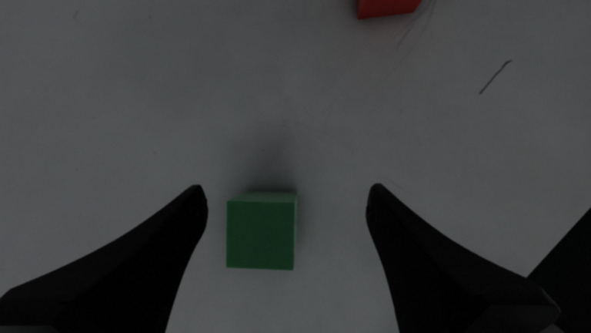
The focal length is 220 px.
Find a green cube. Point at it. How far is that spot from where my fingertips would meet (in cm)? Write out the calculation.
Where the fingertips would meet: at (286, 203), depth ~ 11.9 cm
Green cube: at (255, 230), depth ~ 15.9 cm
Forward = object depth - fingertip depth = 15.9 - 11.9 = 4.0 cm
Right of the fingertips ~ -2.5 cm
Down from the fingertips ~ 2.6 cm
Straight-line distance = sqrt(forward**2 + right**2 + down**2) = sqrt(4.0**2 + (-2.5)**2 + 2.6**2) = 5.4 cm
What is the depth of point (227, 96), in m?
0.207
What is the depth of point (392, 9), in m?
0.190
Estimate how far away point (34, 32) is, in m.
0.214
